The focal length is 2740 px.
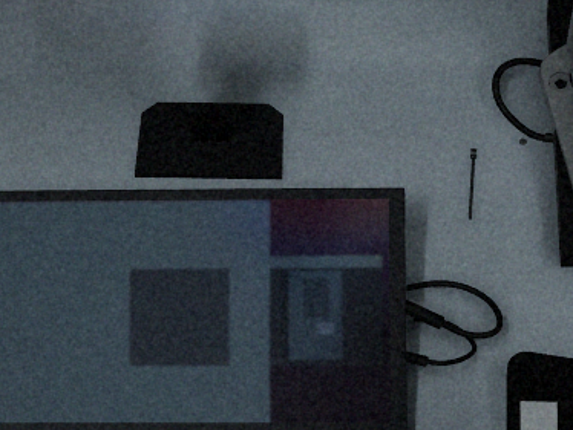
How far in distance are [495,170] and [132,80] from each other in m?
0.26

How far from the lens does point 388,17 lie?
193.1cm

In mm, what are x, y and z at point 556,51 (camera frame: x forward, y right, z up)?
(1878, 185, 112)

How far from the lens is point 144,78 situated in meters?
1.91

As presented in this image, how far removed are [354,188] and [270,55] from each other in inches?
6.52

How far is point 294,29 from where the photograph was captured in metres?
1.93

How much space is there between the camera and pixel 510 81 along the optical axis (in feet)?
6.23

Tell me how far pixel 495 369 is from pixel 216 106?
27.6 centimetres

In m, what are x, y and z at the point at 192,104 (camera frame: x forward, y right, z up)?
(1.890, -0.065, 0.076)

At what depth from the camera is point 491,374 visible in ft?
5.84

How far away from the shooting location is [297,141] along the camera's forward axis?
6.162 feet

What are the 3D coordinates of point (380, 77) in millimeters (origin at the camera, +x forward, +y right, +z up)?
(1904, 65, 96)

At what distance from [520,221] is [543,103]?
9.7 centimetres

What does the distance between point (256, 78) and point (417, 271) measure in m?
0.19

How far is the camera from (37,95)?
6.245ft

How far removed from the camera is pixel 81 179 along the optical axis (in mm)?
1866

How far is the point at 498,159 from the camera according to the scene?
6.123ft
